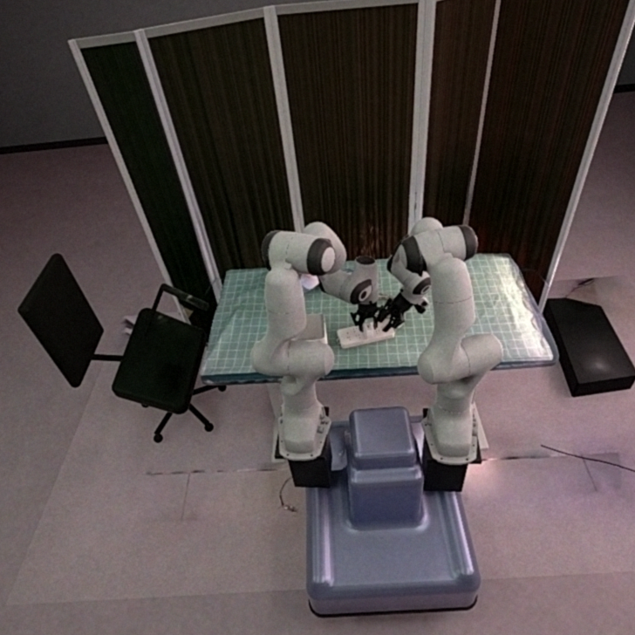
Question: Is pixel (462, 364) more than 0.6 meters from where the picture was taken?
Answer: Yes

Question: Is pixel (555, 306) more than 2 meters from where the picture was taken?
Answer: Yes

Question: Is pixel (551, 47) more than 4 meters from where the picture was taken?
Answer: No

